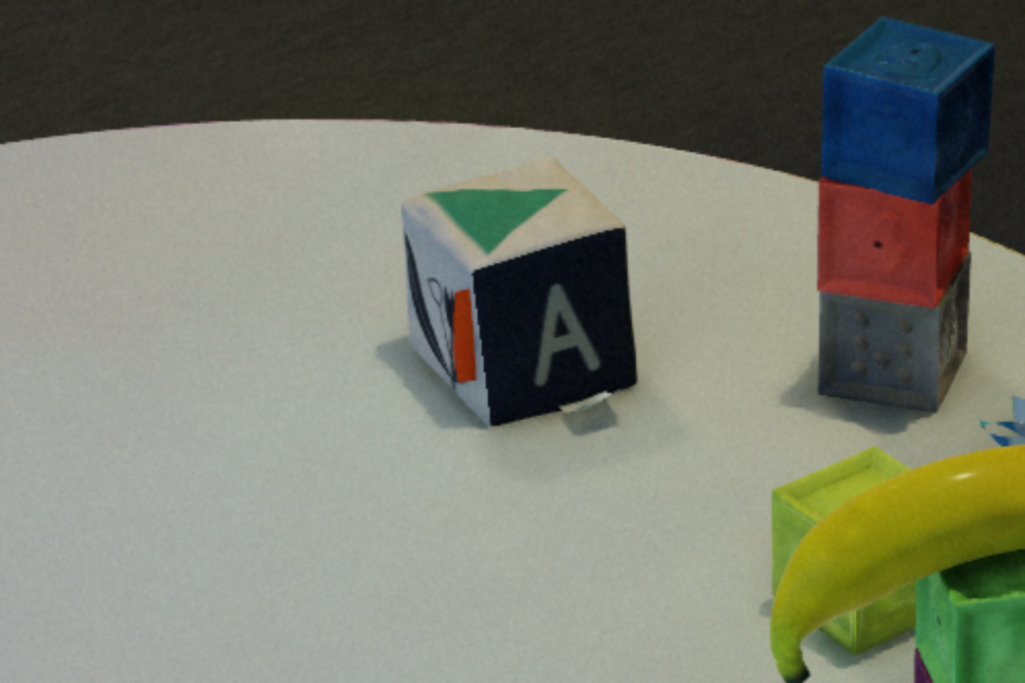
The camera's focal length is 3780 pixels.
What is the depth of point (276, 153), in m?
1.880
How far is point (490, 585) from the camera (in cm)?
156.2
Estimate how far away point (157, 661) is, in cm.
152.2
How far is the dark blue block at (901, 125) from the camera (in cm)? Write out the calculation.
True size ~ 7.5 cm
Edge pixels: (885, 193), (925, 27)
Apparent size = sqrt((925 - 885)**2 + (193 - 27)**2) = 171 px
Depth = focal length * true size / apparent size = 3780 * 7.5 / 171 = 165.8 cm
